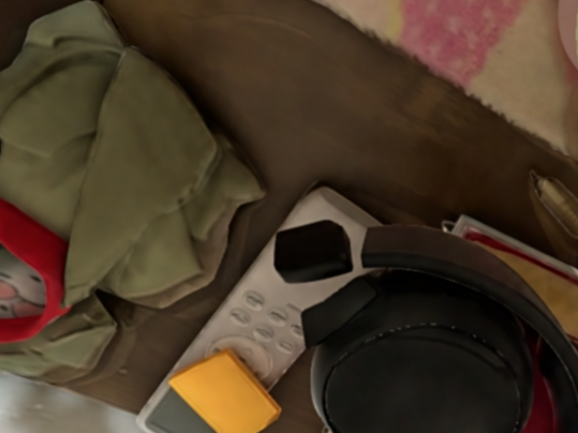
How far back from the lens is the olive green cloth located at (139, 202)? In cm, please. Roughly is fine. About 22 cm.
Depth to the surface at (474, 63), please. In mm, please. About 194 mm from the camera.
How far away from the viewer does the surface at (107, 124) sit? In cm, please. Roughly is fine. Around 22 cm.
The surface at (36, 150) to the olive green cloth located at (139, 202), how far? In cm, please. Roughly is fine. Around 4 cm.
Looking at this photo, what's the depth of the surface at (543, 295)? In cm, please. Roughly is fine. Close to 19 cm.
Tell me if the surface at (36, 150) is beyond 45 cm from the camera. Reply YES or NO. NO.
